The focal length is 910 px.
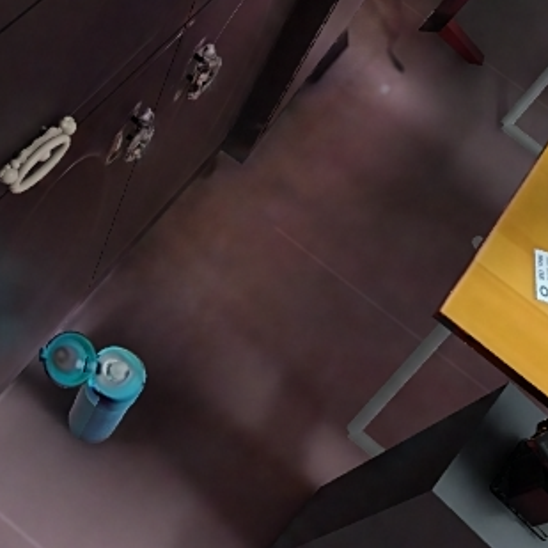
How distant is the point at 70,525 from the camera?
3.871 feet

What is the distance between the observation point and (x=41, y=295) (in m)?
0.994

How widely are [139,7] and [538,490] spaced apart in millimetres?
503

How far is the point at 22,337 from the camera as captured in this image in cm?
106.5

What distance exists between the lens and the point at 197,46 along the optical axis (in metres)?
0.842

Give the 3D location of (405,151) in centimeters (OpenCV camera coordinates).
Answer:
(23.1, -21.8, 161.1)

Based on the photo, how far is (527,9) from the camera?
1869mm

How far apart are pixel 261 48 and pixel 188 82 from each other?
270 millimetres

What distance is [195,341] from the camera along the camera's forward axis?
133.8 centimetres

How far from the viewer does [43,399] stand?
123.2 cm

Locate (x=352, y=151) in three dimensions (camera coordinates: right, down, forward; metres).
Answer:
(0.135, -0.213, 1.574)

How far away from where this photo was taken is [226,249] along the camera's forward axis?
1.417m

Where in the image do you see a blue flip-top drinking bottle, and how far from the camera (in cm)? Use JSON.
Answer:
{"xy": [68, 352], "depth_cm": 103.4}
